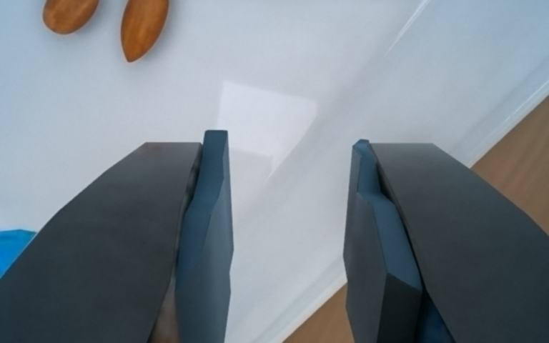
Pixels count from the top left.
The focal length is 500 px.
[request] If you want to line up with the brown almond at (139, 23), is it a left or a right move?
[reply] I'm going with left.
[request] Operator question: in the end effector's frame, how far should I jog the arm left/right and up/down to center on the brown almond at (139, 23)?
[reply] Move 0.038 m to the left and 0.015 m up.
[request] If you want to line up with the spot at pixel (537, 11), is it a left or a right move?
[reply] I'm going with right.
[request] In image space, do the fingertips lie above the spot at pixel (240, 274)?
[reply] Yes.
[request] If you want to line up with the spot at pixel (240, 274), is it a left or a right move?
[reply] I'm going with left.
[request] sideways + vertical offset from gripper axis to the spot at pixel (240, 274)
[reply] To center the spot at pixel (240, 274) on the tool axis, the gripper moves 0.014 m to the left and 0.068 m down.
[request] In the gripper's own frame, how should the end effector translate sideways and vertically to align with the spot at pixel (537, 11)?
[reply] To center the spot at pixel (537, 11) on the tool axis, the gripper moves 0.053 m to the right and 0.023 m up.
